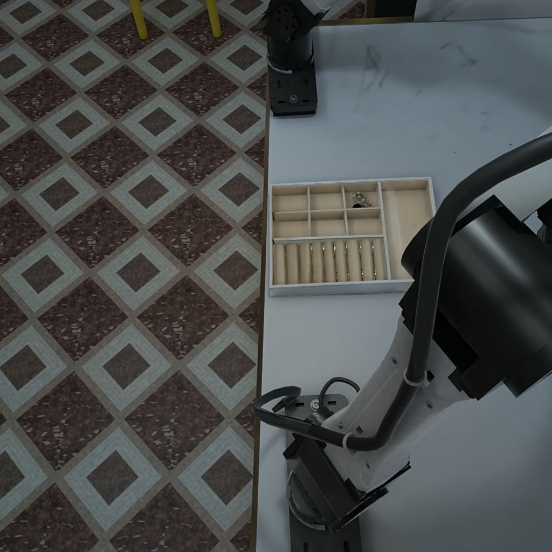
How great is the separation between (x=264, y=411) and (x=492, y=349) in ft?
0.80

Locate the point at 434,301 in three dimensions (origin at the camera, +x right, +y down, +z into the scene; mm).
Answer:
(76, 12, 279)

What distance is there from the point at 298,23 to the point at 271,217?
0.852 ft

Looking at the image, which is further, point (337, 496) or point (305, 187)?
point (305, 187)

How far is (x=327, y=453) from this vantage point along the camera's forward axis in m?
0.47

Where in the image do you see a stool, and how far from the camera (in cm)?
(142, 29), 199.3 cm

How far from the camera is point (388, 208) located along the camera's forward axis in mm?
773

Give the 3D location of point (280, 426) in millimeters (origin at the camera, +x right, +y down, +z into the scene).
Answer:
(3, 116, 447)

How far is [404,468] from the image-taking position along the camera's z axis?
47.1 centimetres

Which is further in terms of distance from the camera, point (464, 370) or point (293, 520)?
point (293, 520)

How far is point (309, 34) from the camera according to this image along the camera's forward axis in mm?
822

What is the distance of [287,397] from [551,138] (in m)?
0.45

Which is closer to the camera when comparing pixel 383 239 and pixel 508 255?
pixel 508 255

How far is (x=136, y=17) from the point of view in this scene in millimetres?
1951

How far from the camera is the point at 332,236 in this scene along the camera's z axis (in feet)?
2.41

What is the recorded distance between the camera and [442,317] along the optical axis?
32.7 centimetres

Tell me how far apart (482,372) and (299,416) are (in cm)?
36.5

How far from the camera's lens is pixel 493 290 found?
273 millimetres
